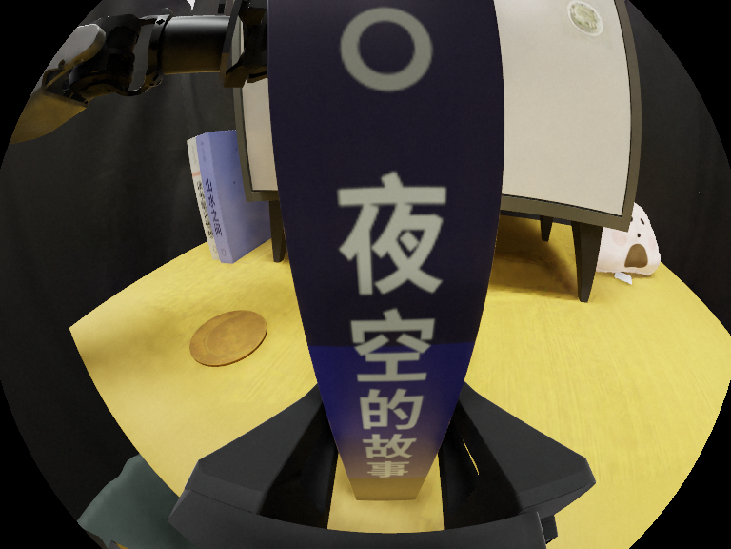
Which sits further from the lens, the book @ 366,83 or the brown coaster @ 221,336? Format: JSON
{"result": "brown coaster"}
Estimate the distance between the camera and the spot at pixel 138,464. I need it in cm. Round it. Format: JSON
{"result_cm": 59}
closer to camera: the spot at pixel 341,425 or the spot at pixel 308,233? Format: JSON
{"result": "spot at pixel 308,233"}
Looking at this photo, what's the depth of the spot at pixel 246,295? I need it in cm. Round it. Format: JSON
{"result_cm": 35}
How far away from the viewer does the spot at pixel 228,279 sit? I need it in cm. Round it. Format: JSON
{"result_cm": 40}
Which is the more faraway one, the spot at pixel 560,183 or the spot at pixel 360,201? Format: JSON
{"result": "spot at pixel 560,183"}
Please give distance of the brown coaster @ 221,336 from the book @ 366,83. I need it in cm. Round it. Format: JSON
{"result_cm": 31}
